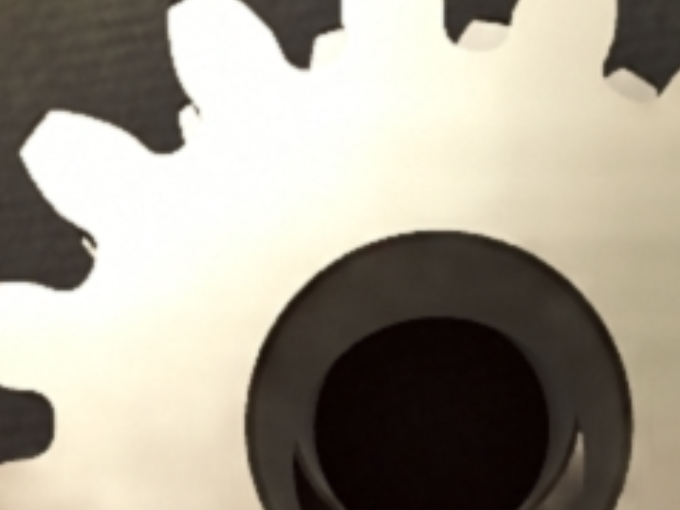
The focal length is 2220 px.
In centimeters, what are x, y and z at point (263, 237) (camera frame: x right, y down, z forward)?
(-0.3, -0.1, 9.2)

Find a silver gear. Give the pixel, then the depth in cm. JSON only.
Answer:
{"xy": [615, 255], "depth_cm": 9.1}

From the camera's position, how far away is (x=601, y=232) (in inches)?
3.61

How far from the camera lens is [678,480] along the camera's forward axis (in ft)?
0.29

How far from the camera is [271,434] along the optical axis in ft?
0.33

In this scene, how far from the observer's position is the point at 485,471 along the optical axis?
0.469ft

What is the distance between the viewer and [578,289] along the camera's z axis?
3.59 inches

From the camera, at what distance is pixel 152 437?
0.299 feet

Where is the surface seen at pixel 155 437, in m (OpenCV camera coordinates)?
(-0.007, 0.007, 0.091)

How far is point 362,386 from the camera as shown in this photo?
0.472ft

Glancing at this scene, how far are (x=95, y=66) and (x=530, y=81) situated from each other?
0.06 meters

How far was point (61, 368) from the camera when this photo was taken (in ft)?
0.30
